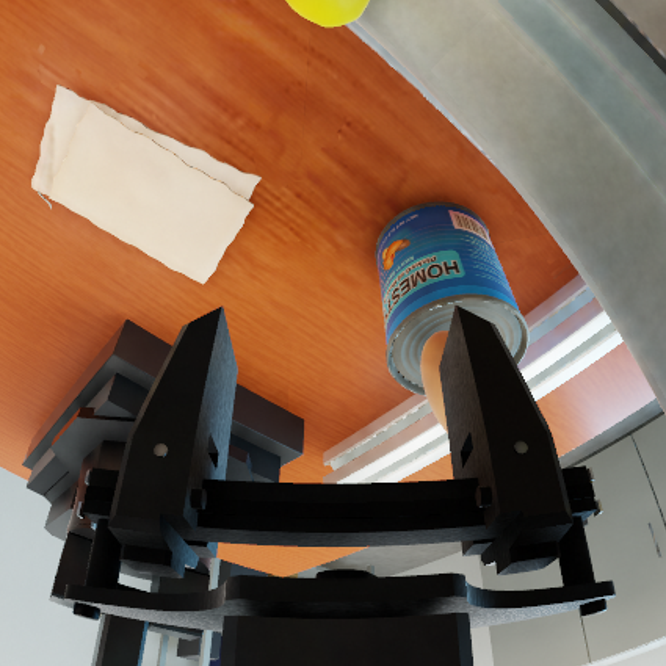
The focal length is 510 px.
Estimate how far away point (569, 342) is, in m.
0.281
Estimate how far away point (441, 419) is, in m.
0.196
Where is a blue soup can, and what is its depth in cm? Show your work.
Location: (431, 224)
Edges: (379, 272), (490, 239)
Size in pixels = √((490 − 379)² + (272 − 239)²) = 116 px
Actual size ≈ 6.0 cm
Distance = focal length × actual size / size in pixels = 510 × 6.0 / 116 = 26.4 cm
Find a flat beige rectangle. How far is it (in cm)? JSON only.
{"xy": [116, 162], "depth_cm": 24.7}
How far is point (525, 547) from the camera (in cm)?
7.8
